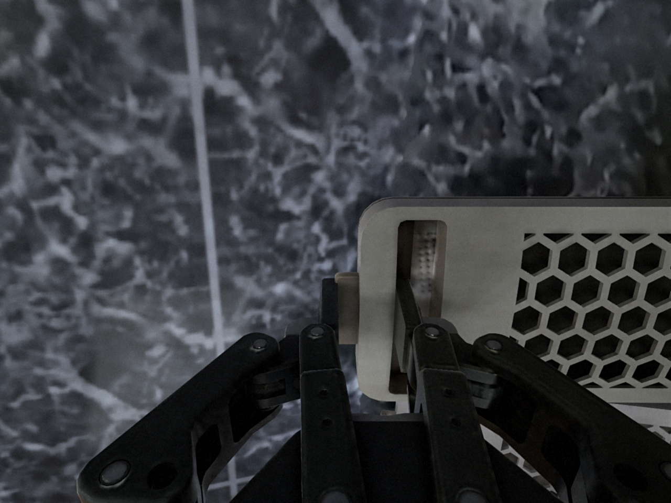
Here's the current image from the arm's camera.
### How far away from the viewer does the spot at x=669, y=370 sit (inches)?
About 7.3 inches.

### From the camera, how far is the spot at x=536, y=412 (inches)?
About 4.0 inches.

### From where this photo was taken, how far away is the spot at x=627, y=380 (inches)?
About 6.5 inches.

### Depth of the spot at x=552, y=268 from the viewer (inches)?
About 5.8 inches.

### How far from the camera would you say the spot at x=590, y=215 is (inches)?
About 5.6 inches.

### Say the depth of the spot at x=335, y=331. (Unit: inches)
About 5.1 inches.

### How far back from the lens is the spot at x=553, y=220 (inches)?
About 5.6 inches.

